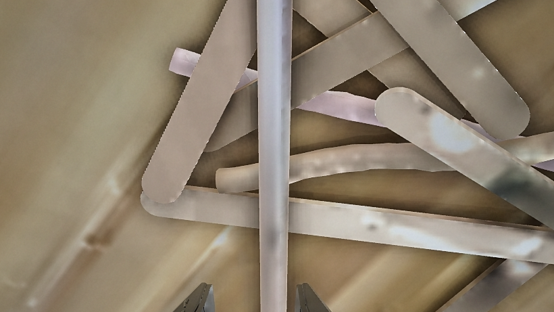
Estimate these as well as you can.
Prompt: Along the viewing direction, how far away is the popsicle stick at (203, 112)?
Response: 13.3 cm

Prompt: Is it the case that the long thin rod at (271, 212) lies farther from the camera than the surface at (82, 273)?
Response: nope

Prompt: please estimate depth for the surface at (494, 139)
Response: 14.0 cm

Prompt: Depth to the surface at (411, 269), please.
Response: 16.6 cm

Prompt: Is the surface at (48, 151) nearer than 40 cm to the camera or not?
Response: yep

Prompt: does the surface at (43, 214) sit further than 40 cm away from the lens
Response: nope

